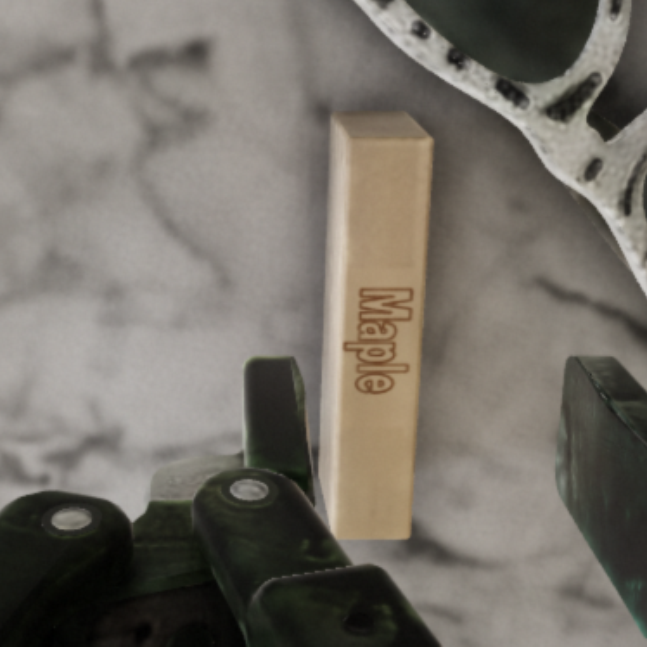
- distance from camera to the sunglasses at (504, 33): 0.190 m
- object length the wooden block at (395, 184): 0.078 m
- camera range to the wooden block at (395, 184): 0.192 m
